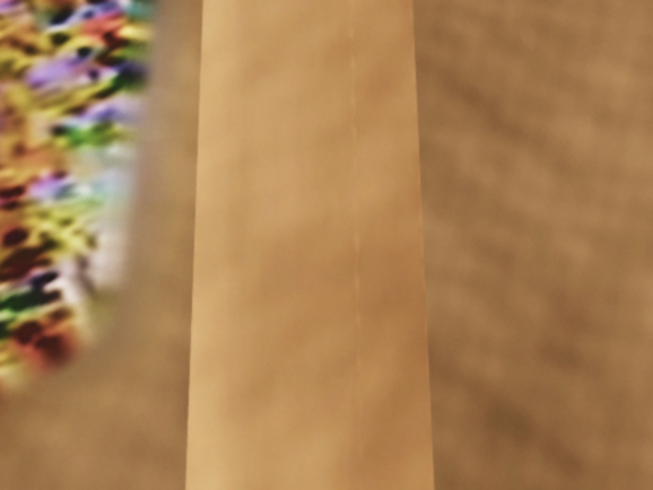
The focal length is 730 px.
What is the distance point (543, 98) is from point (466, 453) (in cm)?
8.7

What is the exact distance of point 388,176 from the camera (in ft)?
0.322

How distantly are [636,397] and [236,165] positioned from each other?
0.115 m

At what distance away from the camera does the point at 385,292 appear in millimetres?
94

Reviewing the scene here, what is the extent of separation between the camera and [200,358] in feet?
0.297

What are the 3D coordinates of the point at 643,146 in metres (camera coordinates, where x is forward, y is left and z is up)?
(0.179, -0.078, 0.024)

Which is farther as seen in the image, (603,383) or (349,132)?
(603,383)

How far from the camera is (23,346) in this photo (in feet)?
0.494

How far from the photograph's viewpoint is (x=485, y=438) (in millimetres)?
157

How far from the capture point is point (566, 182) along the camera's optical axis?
17.4 cm

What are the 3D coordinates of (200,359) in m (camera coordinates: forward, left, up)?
(0.090, 0.016, -0.014)

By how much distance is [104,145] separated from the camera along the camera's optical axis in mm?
163

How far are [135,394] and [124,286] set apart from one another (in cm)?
2.3

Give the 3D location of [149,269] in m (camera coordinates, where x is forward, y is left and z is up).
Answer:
(0.158, 0.038, -0.005)

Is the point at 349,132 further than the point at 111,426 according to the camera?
No

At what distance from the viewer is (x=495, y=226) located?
0.556ft

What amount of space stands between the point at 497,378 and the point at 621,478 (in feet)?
0.111

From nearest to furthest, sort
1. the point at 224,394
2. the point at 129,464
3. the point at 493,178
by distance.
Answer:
the point at 224,394 → the point at 129,464 → the point at 493,178

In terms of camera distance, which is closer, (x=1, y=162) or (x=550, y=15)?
(x=1, y=162)

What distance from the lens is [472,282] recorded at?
165 millimetres

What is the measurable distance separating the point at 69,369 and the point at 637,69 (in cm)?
15.3

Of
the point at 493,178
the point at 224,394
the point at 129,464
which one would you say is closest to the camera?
the point at 224,394

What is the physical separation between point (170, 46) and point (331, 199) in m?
0.093
